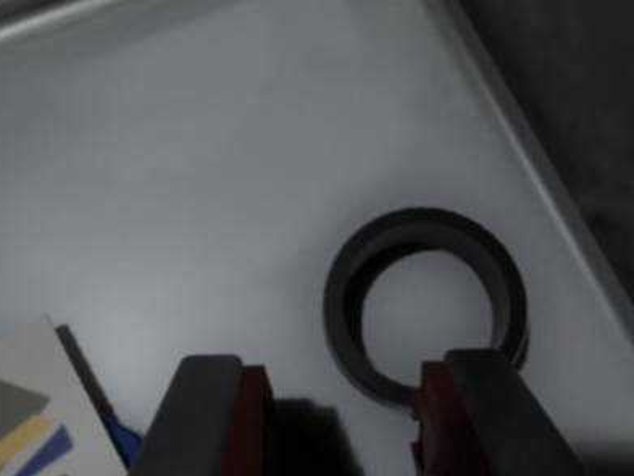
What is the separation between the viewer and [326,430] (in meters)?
0.09

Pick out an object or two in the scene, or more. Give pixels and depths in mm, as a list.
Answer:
- black ring [513,313]: 86 mm

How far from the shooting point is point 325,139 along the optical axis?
102mm

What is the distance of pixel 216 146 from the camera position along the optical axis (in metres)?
0.10

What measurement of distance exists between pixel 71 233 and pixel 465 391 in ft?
0.19

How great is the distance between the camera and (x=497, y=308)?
92 mm

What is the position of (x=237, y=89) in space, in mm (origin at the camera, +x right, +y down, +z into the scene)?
(-10, -20, 104)

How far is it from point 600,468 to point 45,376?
0.06 metres

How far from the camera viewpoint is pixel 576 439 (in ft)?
0.30

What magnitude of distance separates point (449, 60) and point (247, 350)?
4.7 centimetres

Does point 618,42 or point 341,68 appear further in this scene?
point 341,68

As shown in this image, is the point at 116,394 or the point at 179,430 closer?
the point at 179,430

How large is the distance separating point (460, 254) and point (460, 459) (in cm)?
4.5

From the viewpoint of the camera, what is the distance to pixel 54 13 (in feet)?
0.35

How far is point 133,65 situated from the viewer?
4.13 inches

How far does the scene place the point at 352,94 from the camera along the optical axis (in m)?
0.10

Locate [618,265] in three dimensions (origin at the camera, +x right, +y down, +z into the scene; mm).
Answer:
(36, 3, 95)
